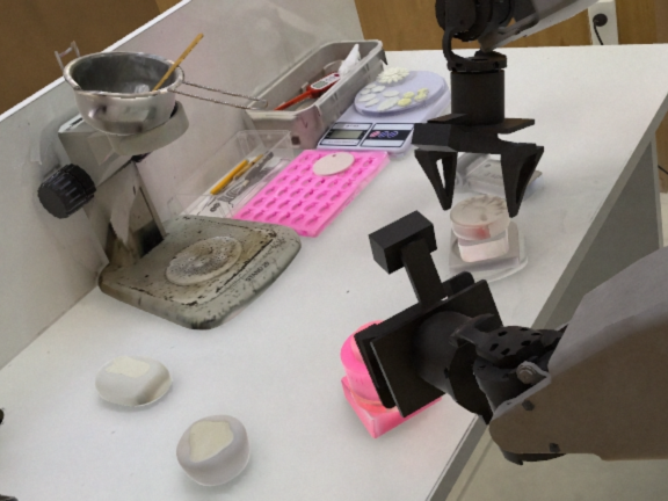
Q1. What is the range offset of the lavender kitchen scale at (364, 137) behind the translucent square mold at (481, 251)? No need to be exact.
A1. Approximately 35 cm

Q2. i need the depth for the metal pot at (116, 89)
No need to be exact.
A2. Approximately 105 cm

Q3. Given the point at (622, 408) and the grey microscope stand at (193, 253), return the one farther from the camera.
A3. The grey microscope stand at (193, 253)

